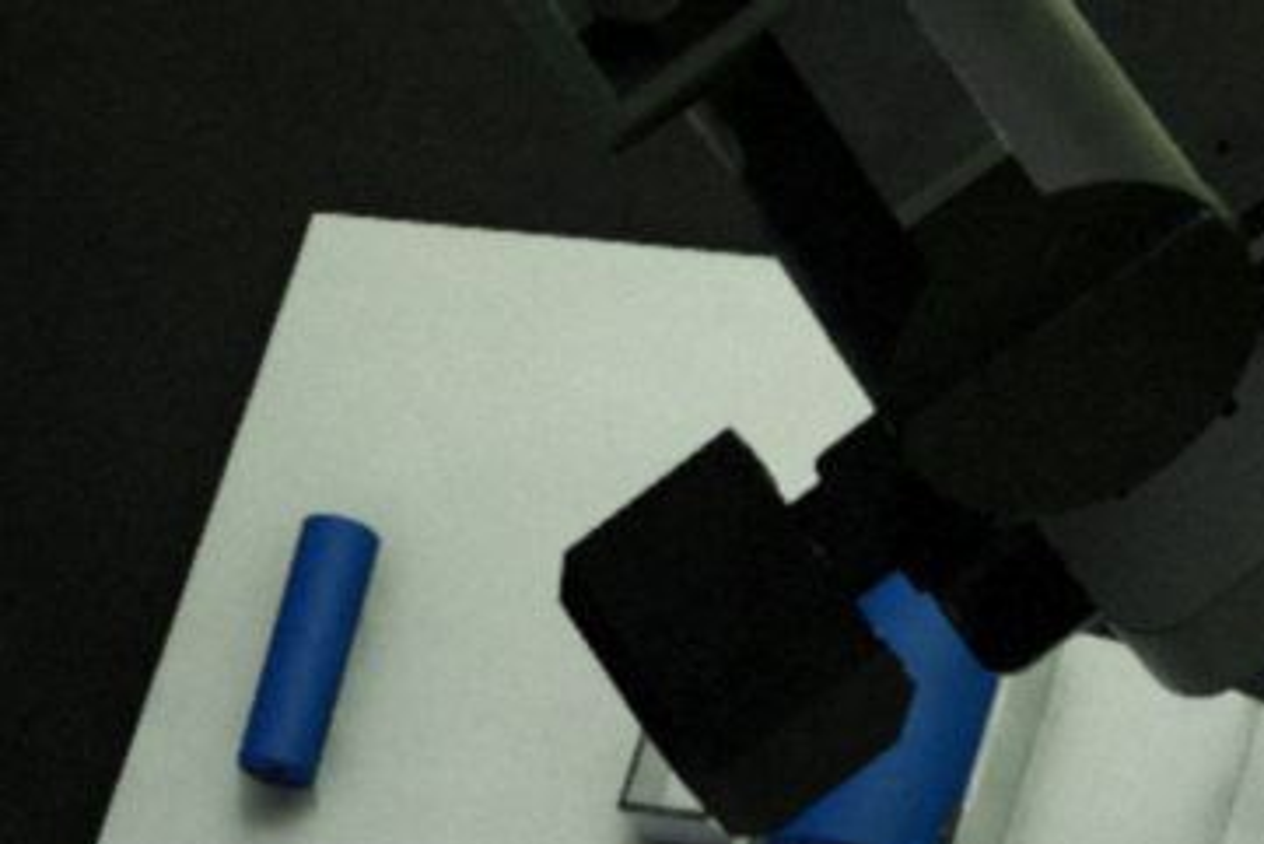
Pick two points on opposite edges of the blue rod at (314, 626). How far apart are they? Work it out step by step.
Actual size ≈ 5.1 cm
Edge pixels: (272, 783), (344, 518)
Apparent size = √((344 - 272)² + (783 - 518)²) = 275 px
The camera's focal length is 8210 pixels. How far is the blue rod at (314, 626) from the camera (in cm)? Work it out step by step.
Depth = focal length · actual size / apparent size = 8210 · 5.1 / 275 = 152.3 cm
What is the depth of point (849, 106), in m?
1.158
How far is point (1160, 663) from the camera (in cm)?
124.3
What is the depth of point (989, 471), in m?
1.171
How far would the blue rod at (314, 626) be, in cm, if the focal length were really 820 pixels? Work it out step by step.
Depth = focal length · actual size / apparent size = 820 · 5.1 / 275 = 15.2 cm
